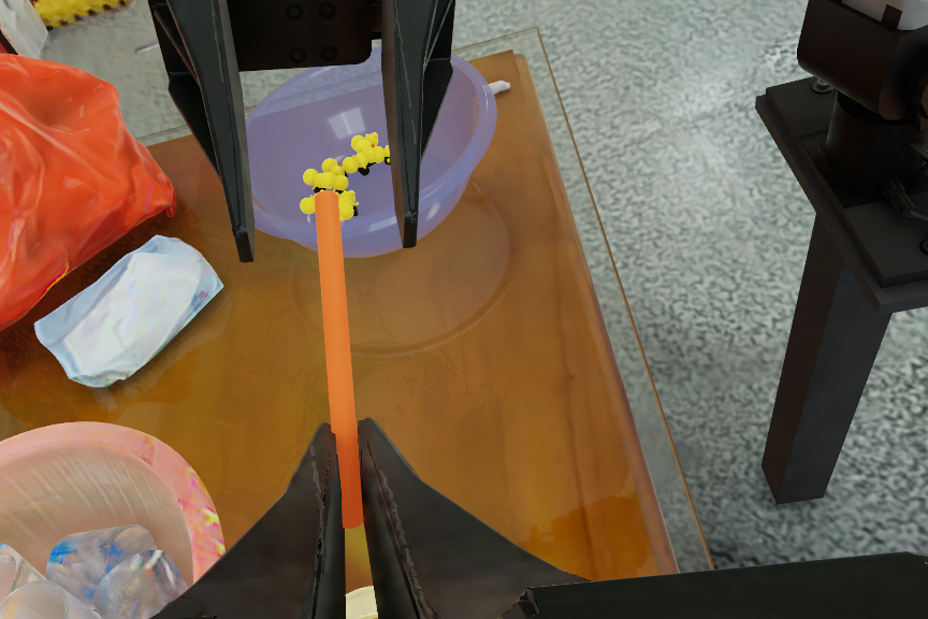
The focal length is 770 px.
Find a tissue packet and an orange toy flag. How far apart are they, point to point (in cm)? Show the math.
Tissue packet: pixel (182, 278), depth ≈ 64.6 cm
Orange toy flag: pixel (328, 202), depth ≈ 13.9 cm
Offset in the image plane ≈ 15.5 cm
Depth offset = 64.6 − 13.9 = 50.7 cm
Straight-line distance = √(offset in the image plane² + depth offset²) = √(15.5² + 50.7²) = 53.0 cm
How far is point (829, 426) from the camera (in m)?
0.784
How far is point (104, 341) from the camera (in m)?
0.635
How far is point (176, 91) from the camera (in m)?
0.221
